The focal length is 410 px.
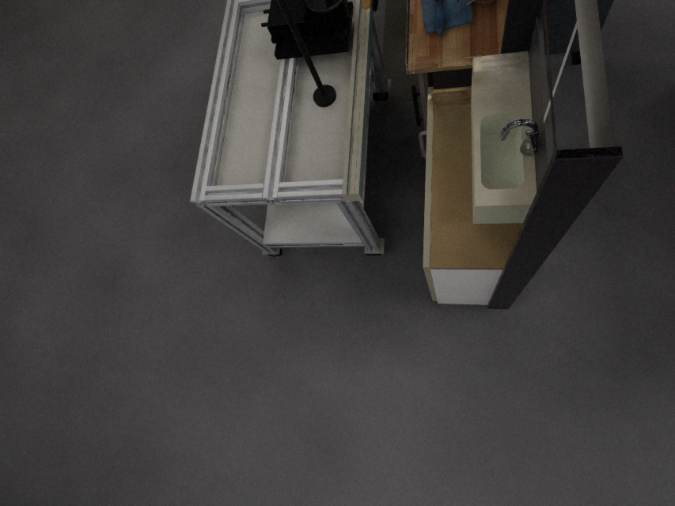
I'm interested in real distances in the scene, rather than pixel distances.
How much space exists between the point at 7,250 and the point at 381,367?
167.4 cm

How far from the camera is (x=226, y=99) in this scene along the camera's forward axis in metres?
1.103

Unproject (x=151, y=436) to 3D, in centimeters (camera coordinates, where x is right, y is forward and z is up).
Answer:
(-61.4, 139.3, -61.0)

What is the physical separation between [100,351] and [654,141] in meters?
1.987

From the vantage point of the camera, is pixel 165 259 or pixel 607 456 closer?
pixel 607 456

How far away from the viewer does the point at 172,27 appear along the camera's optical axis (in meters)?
1.955

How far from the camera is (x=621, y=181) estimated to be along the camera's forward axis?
1.229 m

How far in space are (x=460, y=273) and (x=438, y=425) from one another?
0.529 meters

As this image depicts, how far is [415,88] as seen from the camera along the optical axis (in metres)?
1.065

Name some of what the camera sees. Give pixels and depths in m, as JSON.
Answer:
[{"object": "cabinet", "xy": [428, 273], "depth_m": 0.928}]

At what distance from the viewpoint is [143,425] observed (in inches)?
55.61

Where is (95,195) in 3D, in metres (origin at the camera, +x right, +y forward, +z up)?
(-1.014, 1.773, 0.240)

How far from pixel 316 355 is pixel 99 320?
2.844ft

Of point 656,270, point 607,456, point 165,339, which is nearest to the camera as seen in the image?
point 607,456

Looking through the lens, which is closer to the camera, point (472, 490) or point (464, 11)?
point (464, 11)

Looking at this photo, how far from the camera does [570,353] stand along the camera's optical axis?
44.67 inches

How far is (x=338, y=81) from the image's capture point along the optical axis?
1.042 meters

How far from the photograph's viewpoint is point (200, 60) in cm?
184.5
